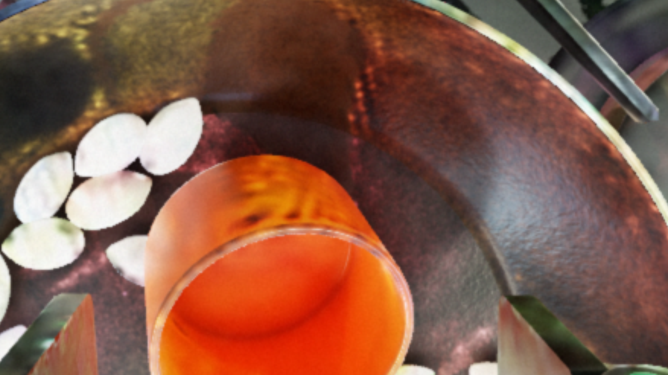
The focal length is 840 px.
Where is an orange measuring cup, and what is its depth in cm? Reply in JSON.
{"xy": [257, 227], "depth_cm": 15.3}
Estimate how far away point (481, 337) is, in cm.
20.8
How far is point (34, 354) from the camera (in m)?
0.119
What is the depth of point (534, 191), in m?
0.190
